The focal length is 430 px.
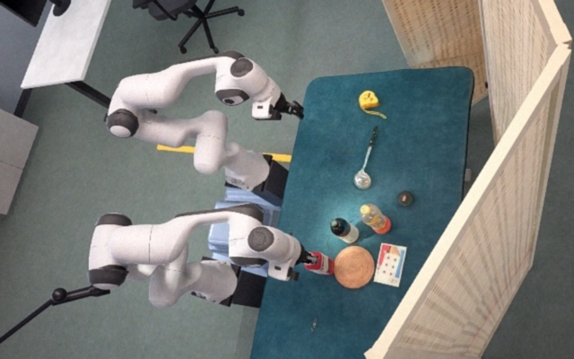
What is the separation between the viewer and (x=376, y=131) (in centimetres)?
173.4

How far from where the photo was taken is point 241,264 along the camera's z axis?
120.5 centimetres

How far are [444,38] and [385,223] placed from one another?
83.6 centimetres

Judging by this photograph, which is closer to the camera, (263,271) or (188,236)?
(188,236)

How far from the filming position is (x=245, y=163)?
5.843 feet

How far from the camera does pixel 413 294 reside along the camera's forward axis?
53.7 cm

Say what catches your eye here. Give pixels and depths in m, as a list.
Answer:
- silver ladle [360,181]: 1.663 m
- yellow tape measure [369,98]: 1.768 m
- fruit drink bottle [380,225]: 1.512 m
- round woven coaster [357,258]: 1.596 m

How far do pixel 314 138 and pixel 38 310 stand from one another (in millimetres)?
1180

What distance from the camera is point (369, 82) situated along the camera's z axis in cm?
183.4

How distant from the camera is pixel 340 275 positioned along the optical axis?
160.4 cm

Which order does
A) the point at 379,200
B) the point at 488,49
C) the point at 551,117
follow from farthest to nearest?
1. the point at 379,200
2. the point at 488,49
3. the point at 551,117

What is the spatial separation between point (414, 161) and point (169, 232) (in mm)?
938

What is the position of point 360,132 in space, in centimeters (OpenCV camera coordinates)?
(30.3, -19.3, 177.3)

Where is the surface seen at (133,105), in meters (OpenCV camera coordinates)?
(-0.503, -0.242, 1.415)

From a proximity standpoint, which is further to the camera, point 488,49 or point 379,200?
point 379,200

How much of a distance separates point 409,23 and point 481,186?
1.271 meters

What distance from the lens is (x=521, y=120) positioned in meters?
0.546

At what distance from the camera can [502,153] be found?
543mm
